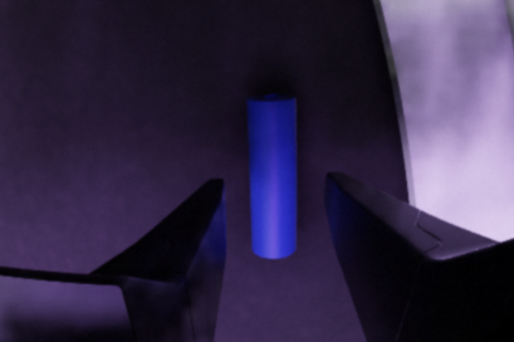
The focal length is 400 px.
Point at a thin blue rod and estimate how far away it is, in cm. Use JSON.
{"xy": [265, 157], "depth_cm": 11.2}
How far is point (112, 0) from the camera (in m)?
0.120
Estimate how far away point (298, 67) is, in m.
0.121
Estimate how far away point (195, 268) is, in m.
0.064
